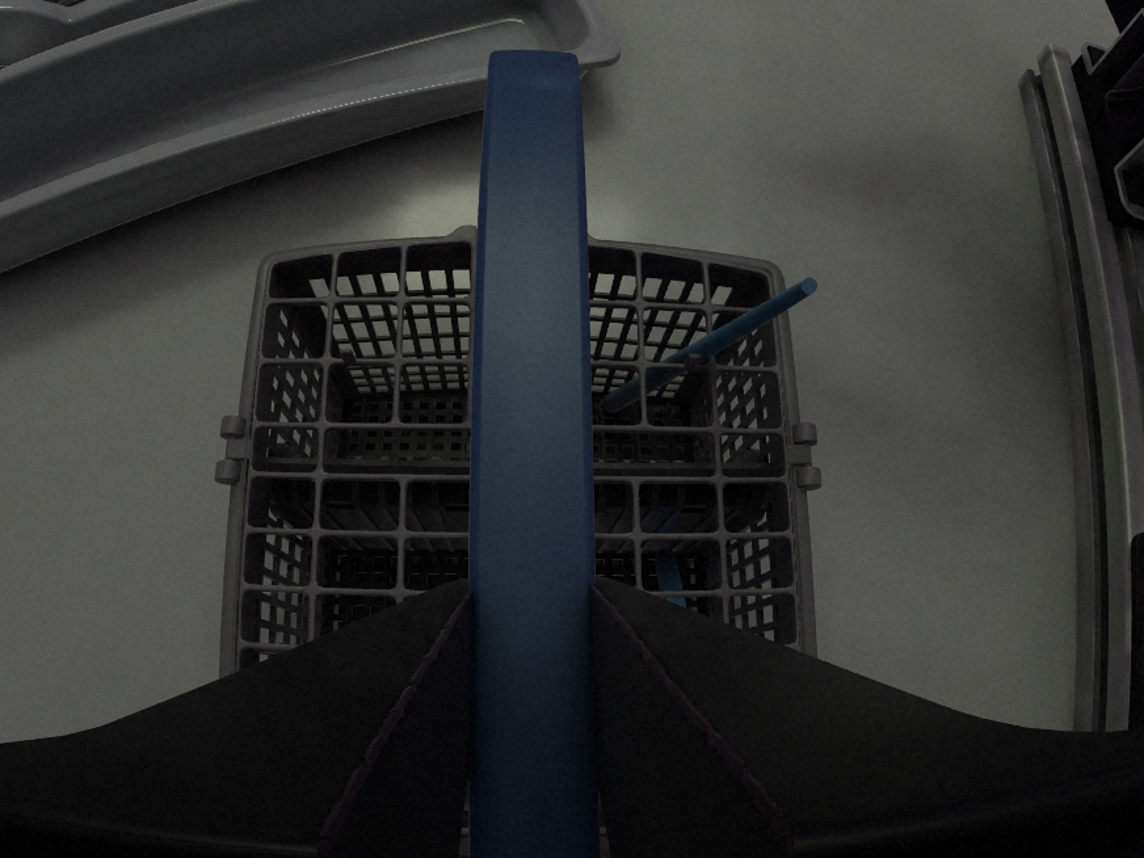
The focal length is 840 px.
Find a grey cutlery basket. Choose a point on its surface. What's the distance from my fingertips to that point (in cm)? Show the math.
Where the fingertips would meet: pixel (529, 615), depth: about 11.5 cm
Grey cutlery basket: pixel (542, 837), depth: about 9.2 cm
Forward = object depth - fingertip depth = 9.2 - 11.5 = -2.3 cm
Right of the fingertips: about 0.2 cm
Down from the fingertips: about 2.3 cm
Distance = sqrt(forward^2 + right^2 + down^2) = sqrt((-2.3)^2 + 0.2^2 + 2.3^2) = 3.3 cm
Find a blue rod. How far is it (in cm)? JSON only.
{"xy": [769, 306], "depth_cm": 16.8}
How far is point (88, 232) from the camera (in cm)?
34.0
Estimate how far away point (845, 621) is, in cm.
32.2
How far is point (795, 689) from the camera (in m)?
0.06
